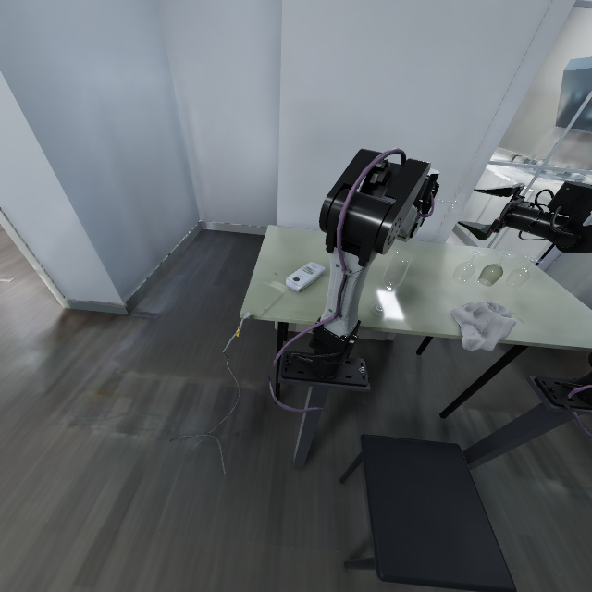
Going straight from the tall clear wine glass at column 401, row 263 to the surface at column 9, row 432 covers 68.4 in.
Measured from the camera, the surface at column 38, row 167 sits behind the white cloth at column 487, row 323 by 14.8 in.
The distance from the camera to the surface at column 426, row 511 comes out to 24.2 in.
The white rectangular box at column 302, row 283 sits 30.3 in from the camera.
